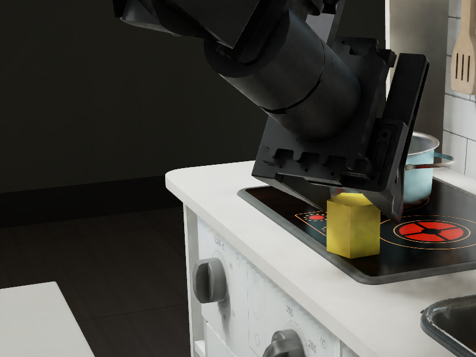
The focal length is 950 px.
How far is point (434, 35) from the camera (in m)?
0.938
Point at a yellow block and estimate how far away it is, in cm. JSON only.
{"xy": [362, 220], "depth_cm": 70.1}
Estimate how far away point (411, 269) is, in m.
0.685
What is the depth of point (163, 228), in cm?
267.5
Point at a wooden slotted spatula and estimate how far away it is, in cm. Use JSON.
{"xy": [469, 53], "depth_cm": 86.9}
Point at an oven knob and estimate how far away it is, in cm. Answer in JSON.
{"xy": [289, 352], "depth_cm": 69.4}
